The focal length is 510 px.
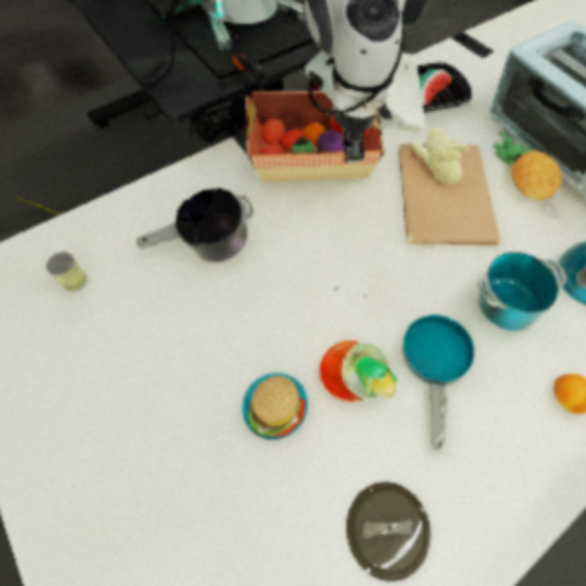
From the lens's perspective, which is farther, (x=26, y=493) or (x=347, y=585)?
(x=26, y=493)

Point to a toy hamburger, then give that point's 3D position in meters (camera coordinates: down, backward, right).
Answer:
(280, 402), at (0.148, -0.751, -0.014)

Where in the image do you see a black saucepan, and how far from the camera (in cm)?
[196,222], 96.5 cm

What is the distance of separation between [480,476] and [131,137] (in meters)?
1.924

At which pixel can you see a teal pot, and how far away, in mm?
[503, 284], 899 mm

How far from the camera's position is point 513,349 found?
844 mm

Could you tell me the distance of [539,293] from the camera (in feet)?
2.833

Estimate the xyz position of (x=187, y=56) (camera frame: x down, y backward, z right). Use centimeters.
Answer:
(-53.4, -110.9, -23.7)

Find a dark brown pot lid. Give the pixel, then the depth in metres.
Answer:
(379, 531), 0.715 metres

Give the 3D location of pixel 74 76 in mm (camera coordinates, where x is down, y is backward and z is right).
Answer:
(-1018, -2357, -1013)

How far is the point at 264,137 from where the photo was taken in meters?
1.040

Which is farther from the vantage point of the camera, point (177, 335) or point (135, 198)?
point (135, 198)

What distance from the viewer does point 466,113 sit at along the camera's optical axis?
1.113 meters

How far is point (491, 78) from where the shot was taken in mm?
1171

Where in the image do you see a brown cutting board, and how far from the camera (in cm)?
(430, 200), 97.5 cm

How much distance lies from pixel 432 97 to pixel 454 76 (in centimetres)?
9.2

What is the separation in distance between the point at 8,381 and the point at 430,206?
772mm

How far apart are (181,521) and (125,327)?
1.020ft

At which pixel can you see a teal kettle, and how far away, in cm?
[579, 268], 84.9 cm

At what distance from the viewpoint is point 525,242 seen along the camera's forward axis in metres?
0.941

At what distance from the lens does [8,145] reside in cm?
215.1

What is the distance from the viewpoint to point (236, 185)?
1030 millimetres

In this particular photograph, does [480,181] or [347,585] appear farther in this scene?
[480,181]
